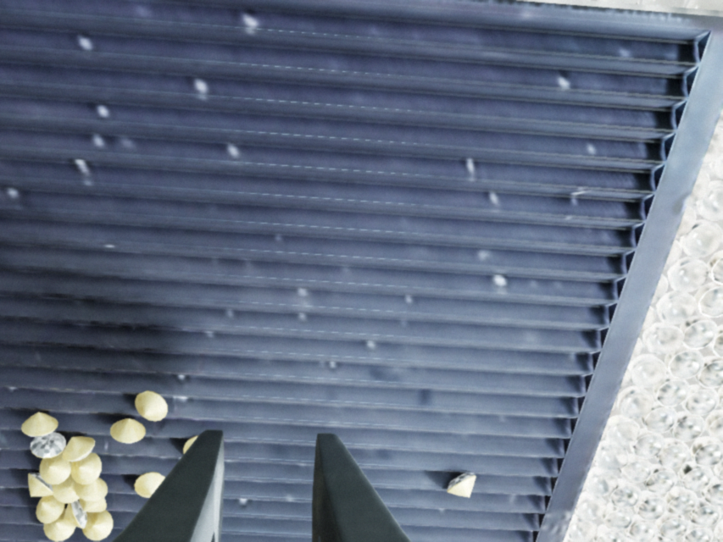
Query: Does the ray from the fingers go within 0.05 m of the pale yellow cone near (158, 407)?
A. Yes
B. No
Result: A
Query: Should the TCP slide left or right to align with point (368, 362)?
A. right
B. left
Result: A
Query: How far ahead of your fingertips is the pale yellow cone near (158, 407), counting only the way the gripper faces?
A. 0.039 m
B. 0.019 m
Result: B
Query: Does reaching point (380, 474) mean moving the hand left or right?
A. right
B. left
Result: A
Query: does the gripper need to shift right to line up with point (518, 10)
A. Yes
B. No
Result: A
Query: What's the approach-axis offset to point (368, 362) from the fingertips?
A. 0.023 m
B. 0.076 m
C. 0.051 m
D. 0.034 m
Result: A
